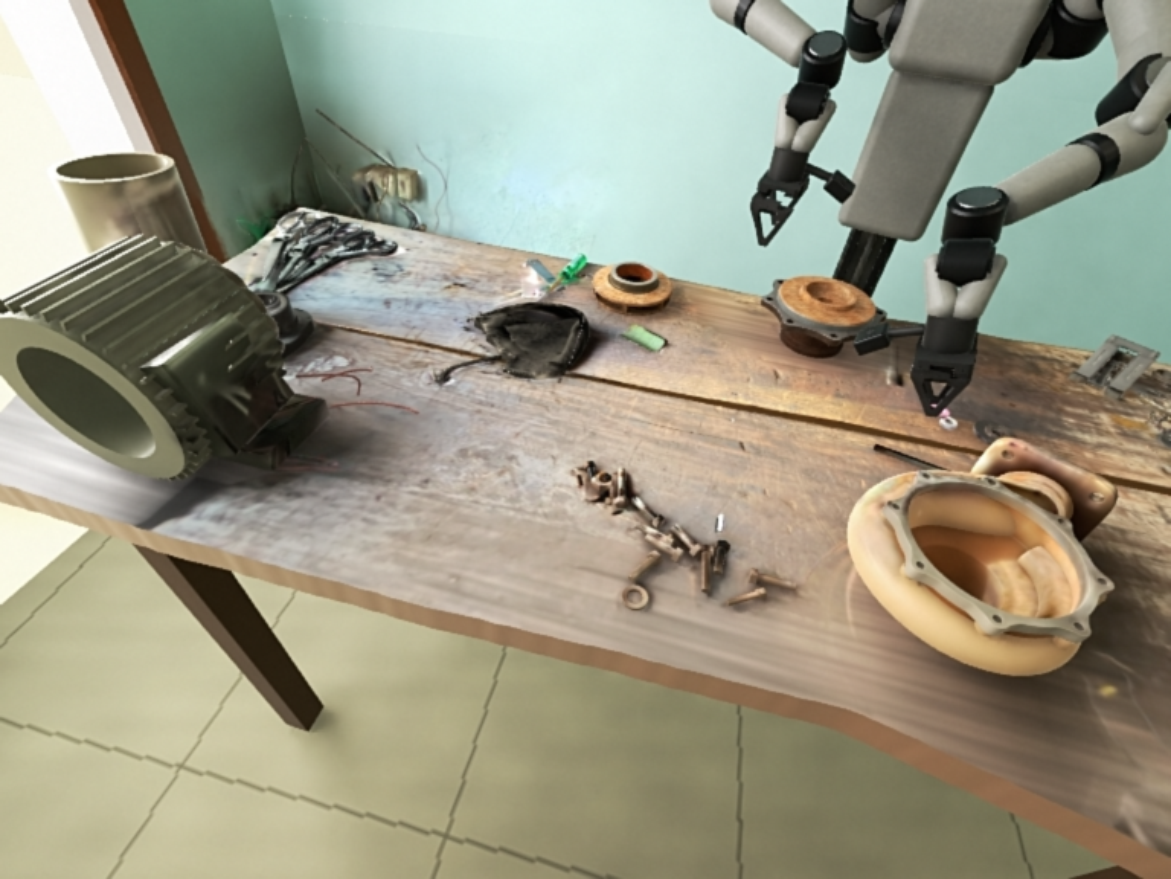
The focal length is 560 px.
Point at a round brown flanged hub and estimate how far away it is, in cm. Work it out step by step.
Location: (798, 307)
Endpoints: (779, 336), (850, 285)
Size in the image = sqrt((850 - 779)^2 + (336 - 285)^2) = 87 px
Actual size: about 13.8 cm
Distance = focal length * actual size / size in the image = 560 * 13.8 / 87 = 88.8 cm
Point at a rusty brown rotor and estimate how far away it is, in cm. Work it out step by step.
Location: (622, 286)
Endpoints: (593, 288), (672, 288)
Size in the image = 672 - 593 = 79 px
Actual size: about 14.1 cm
Distance = focal length * actual size / size in the image = 560 * 14.1 / 79 = 99.9 cm
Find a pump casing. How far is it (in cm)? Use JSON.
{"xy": [1017, 545], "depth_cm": 58.2}
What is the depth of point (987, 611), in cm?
47.1
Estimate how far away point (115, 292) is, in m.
0.535
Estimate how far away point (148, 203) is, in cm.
71.2
